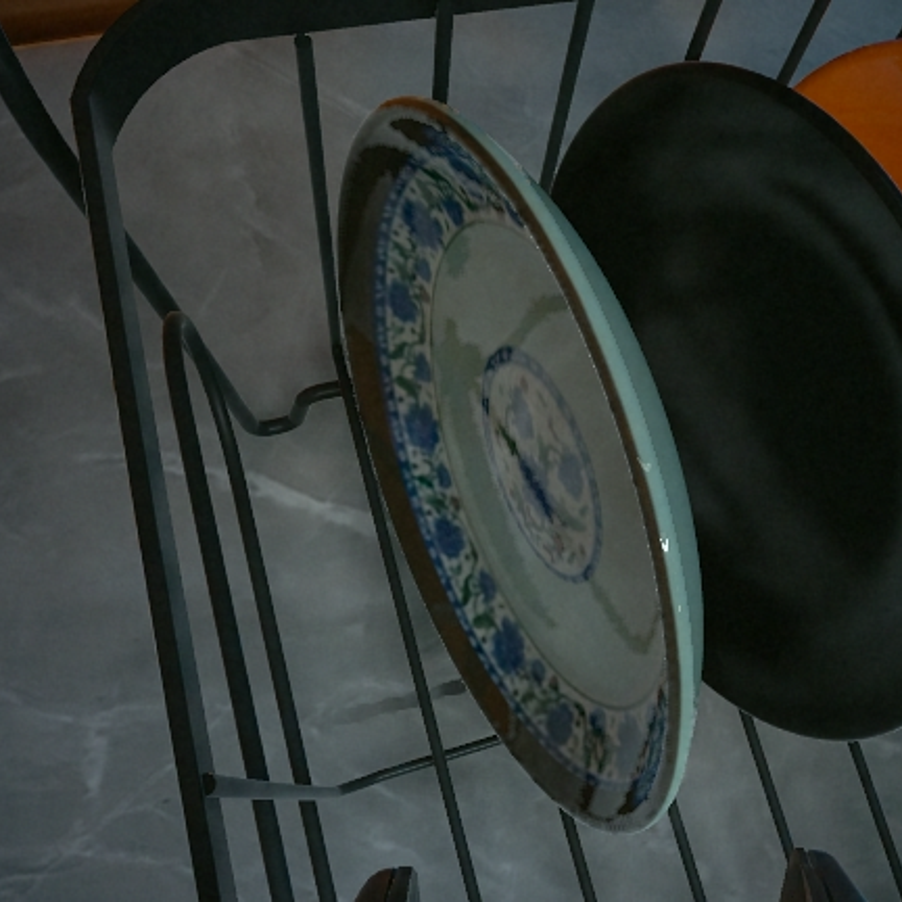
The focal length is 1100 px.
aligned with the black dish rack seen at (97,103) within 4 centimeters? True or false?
False

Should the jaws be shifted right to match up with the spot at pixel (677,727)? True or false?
True

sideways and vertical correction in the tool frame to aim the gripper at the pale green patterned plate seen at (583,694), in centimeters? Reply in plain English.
It's 0.3 centimeters to the left and 8.5 centimeters down.

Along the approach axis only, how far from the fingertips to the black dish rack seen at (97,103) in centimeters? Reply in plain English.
Approximately 10.4 centimeters.

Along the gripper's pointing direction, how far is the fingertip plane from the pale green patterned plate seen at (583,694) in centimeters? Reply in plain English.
11.8 centimeters in the pointing direction.

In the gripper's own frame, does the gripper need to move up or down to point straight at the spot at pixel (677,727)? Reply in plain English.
In the gripper's own frame, pointing straight at the spot at pixel (677,727) requires the gripper to move down.

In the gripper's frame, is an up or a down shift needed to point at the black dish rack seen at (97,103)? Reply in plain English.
In the end effector's frame, the vertical direction toward the black dish rack seen at (97,103) is up.

